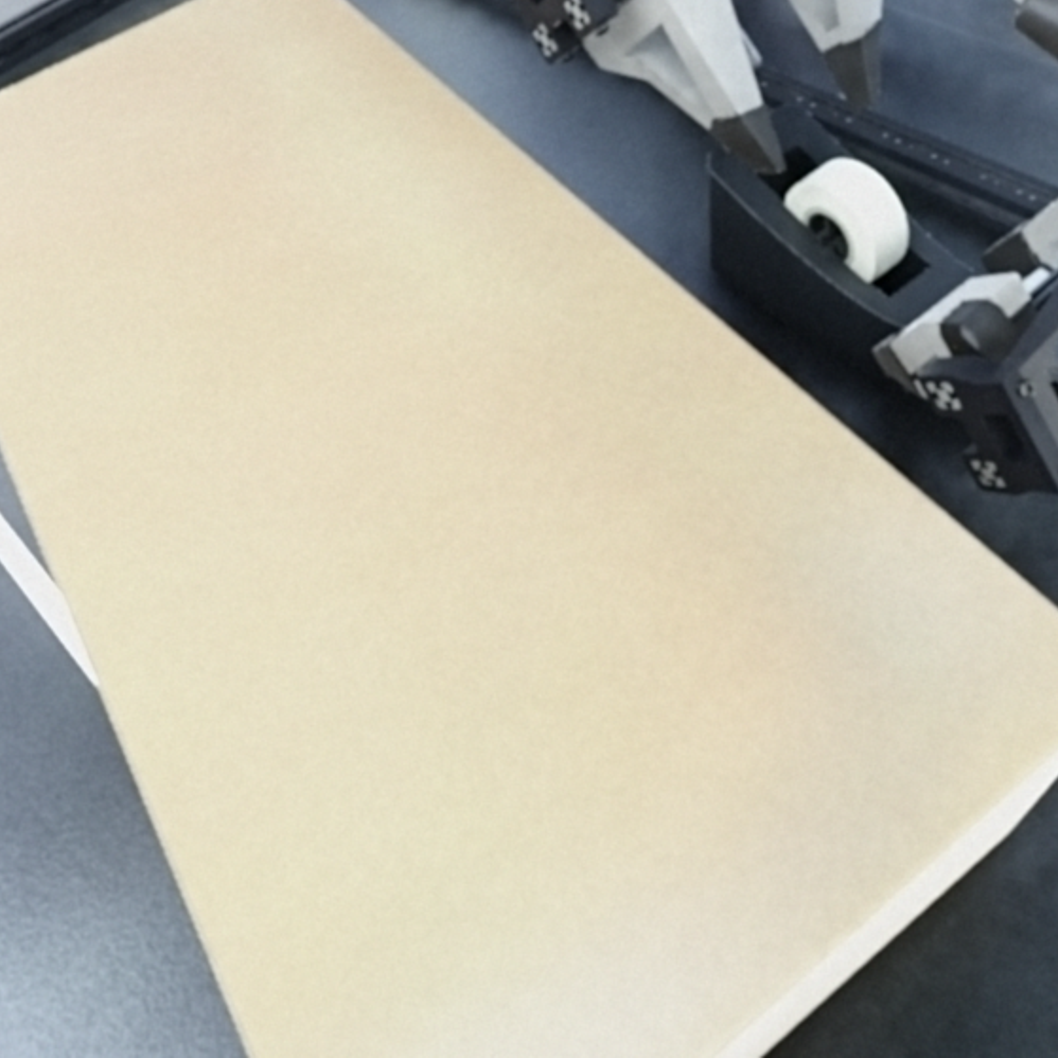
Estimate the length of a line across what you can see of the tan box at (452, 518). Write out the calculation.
True span ~ 19.2 cm
Edge pixels: (166, 852), (664, 272)
Span in the image = sqrt((664 - 166)**2 + (852 - 272)**2) = 764 px
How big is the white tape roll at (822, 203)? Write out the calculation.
True span ~ 4.9 cm
Edge pixels: (817, 170), (892, 264)
Span in the image = sqrt((892 - 817)**2 + (264 - 170)**2) = 120 px
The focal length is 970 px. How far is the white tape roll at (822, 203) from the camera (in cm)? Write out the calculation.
Depth = focal length * true span / span in the image = 970 * 4.9 / 120 = 39.6 cm
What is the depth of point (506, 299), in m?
0.288
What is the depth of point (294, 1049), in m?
0.184
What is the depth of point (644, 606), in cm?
22.5
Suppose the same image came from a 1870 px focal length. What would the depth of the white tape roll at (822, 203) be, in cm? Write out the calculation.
Depth = focal length * true span / span in the image = 1870 * 4.9 / 120 = 76.4 cm
